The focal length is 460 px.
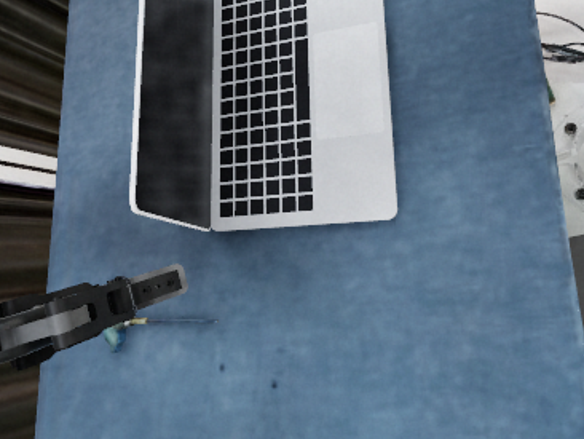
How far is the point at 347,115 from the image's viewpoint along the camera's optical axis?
1.528ft

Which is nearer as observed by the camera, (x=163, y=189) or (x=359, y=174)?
(x=163, y=189)

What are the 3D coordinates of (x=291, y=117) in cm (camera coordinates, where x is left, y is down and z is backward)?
(0.0, -11.2, -49.1)

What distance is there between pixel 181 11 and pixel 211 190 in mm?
190

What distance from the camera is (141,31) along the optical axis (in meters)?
0.325

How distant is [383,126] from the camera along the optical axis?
1.474 feet

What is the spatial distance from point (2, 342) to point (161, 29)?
238mm

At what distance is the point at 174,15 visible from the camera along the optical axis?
15.56 inches

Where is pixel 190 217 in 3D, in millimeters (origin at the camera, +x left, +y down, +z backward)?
(91, -5, -442)

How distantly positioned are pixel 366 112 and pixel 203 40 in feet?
0.630

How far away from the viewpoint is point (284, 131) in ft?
1.616

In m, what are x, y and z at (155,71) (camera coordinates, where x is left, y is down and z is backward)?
(0.102, -0.114, -0.351)

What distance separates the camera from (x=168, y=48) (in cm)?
37.9

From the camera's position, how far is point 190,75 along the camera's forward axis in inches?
17.43

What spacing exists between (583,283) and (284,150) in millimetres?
335

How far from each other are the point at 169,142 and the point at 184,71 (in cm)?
8.3

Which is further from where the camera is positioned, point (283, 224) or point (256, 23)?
point (256, 23)

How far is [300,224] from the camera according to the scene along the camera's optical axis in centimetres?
47.8

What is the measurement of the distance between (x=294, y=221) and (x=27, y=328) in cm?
26.2

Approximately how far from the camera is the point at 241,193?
1.666 feet

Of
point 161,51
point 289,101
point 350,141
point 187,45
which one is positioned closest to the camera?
point 161,51

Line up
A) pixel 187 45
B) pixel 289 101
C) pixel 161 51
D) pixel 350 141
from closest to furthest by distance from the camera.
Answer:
pixel 161 51 → pixel 187 45 → pixel 350 141 → pixel 289 101

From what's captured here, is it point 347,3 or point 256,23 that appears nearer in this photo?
point 347,3
